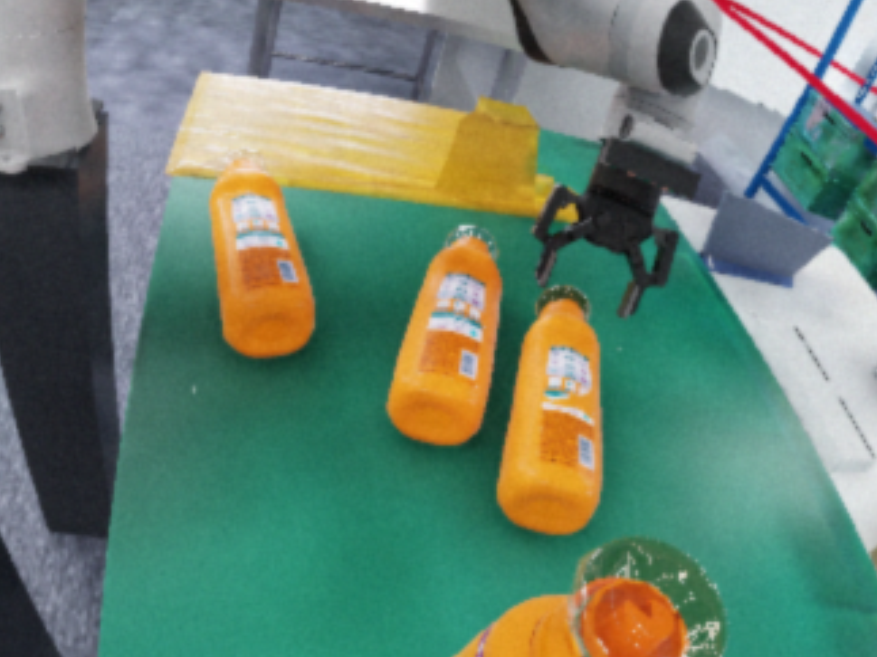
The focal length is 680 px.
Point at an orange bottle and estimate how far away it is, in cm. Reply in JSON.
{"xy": [547, 492], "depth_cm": 52.7}
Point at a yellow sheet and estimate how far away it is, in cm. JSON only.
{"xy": [476, 161], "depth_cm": 91.8}
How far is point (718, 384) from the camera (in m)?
0.79
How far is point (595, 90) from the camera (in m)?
1.83
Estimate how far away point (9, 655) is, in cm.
52.1
